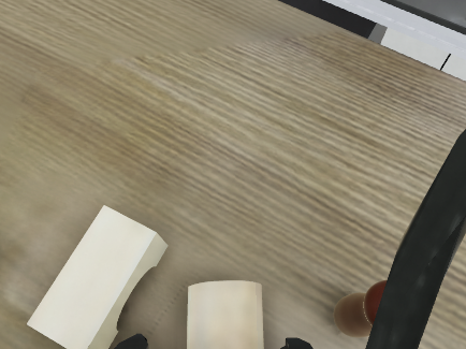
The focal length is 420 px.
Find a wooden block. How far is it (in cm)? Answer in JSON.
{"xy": [99, 297], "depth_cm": 18.3}
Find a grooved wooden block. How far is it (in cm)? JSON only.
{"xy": [209, 348], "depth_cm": 17.4}
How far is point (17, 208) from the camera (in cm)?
22.8
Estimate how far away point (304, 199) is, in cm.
22.6
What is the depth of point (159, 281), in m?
0.213
